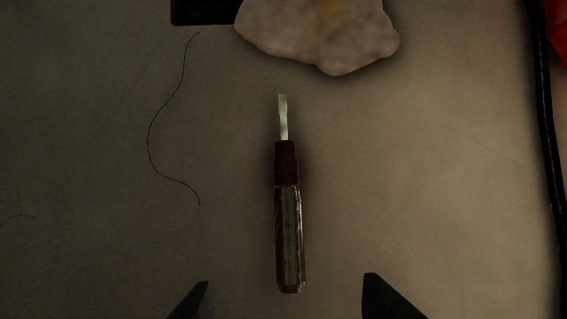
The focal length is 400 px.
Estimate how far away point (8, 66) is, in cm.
18.8
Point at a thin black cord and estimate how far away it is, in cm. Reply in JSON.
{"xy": [559, 201], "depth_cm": 17.9}
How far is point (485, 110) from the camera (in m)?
0.19
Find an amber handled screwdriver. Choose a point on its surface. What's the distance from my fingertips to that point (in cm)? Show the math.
Where the fingertips would meet: at (287, 294), depth ~ 10.7 cm
Amber handled screwdriver: at (282, 168), depth ~ 17.1 cm
Forward = object depth - fingertip depth = 17.1 - 10.7 = 6.4 cm
Right of the fingertips ~ -0.2 cm
Down from the fingertips ~ -3.2 cm
Total distance = sqrt(forward**2 + right**2 + down**2) = sqrt(6.4**2 + (-0.2)**2 + (-3.2)**2) = 7.2 cm
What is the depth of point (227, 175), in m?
0.18
